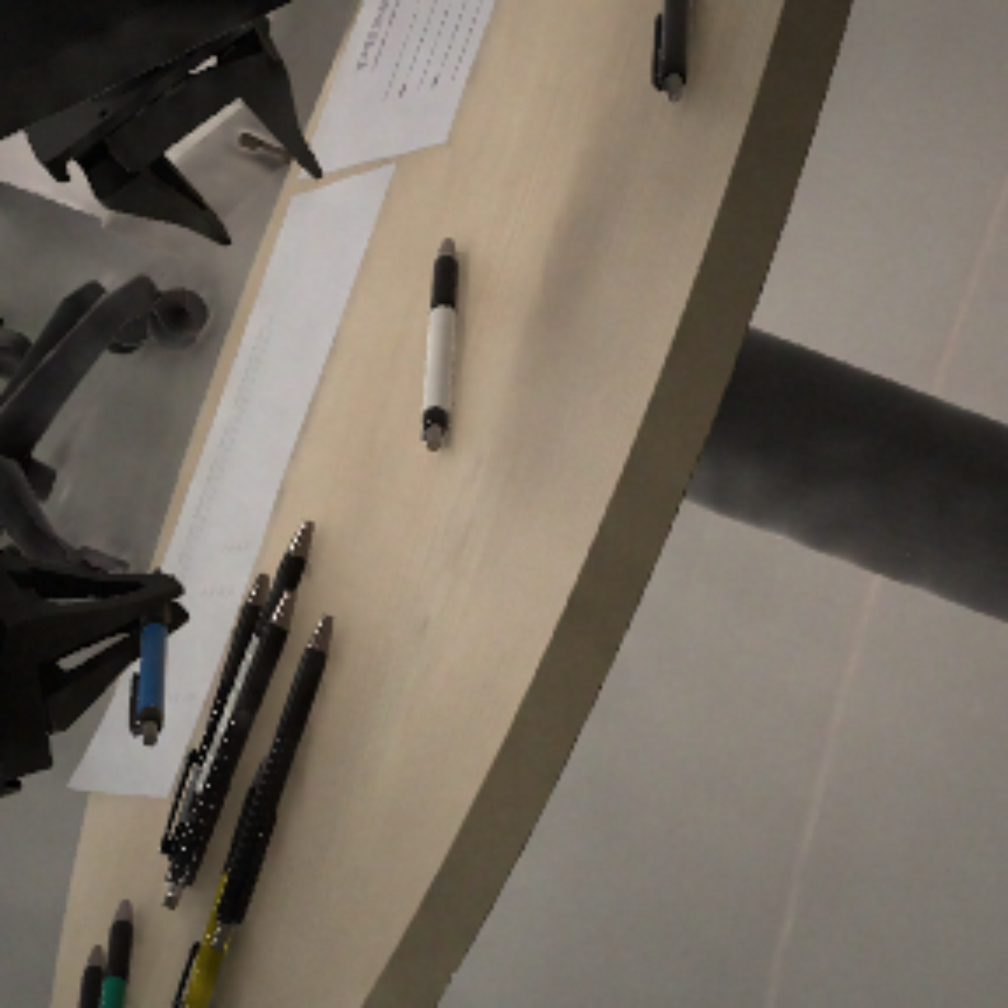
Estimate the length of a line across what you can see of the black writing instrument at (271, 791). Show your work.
Actual size ≈ 12.9 cm
Opposite edges: (218, 951), (318, 651)
Size in the image = √((318 - 218)² + (951 - 651)²) = 316 px
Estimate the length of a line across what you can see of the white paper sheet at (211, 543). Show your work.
Actual size ≈ 30.3 cm
Opposite edges: (117, 793), (352, 175)
Size in the image = √((352 - 117)² + (793 - 175)²) = 661 px
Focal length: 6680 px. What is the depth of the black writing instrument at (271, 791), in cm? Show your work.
Distance from the camera = focal length · actual size / size in the image = 6680 · 12.9 / 316 = 272.7 cm
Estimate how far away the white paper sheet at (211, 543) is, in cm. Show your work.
Distance from the camera = focal length · actual size / size in the image = 6680 · 30.3 / 661 = 306.2 cm
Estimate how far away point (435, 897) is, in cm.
243.3
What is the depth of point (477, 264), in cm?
273.4
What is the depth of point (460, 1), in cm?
295.6
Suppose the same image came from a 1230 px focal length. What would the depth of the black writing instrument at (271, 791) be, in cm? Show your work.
Distance from the camera = focal length · actual size / size in the image = 1230 · 12.9 / 316 = 50.2 cm
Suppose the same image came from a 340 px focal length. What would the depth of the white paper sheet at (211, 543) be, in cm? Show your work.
Distance from the camera = focal length · actual size / size in the image = 340 · 30.3 / 661 = 15.6 cm
